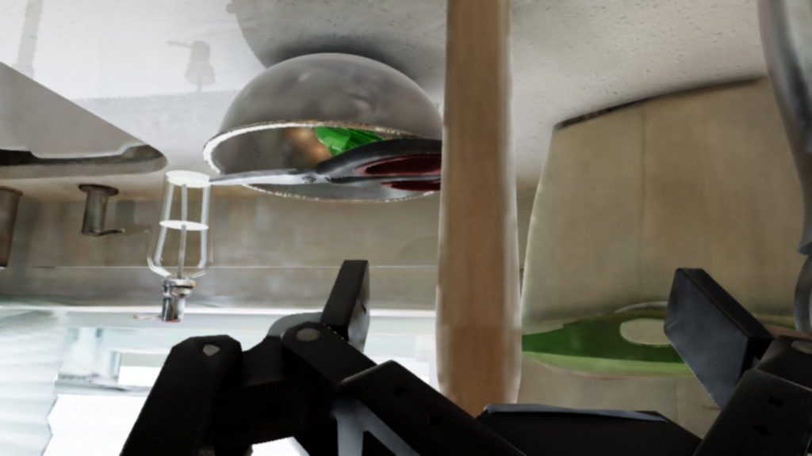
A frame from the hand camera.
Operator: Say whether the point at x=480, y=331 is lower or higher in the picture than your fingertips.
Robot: The point at x=480, y=331 is lower in the picture.
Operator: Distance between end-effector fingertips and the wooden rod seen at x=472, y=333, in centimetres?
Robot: I'd put it at 7.0 centimetres.
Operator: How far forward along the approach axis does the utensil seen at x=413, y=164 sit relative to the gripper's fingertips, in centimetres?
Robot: Roughly 22.3 centimetres.
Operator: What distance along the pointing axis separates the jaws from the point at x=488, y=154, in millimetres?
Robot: Around 92 millimetres forward.
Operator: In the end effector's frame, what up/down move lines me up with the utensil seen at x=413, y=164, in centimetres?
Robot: You'd move 2.5 centimetres down.
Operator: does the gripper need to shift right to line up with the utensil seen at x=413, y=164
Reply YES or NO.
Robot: NO.
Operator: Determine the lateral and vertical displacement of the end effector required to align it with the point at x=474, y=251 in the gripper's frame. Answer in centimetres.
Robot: Move the gripper 0.5 centimetres to the left and 2.2 centimetres down.
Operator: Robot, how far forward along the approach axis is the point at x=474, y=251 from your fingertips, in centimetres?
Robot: Around 6.7 centimetres to go.
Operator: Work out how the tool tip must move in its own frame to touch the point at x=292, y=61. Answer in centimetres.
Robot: The fingertips will meet the point at x=292, y=61 after a gripper-frame move of 11.9 centimetres to the left, 4.3 centimetres up and 23.8 centimetres forward.
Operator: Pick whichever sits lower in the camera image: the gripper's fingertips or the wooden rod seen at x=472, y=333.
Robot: In the camera image, the wooden rod seen at x=472, y=333 appears lower than the gripper's fingertips.
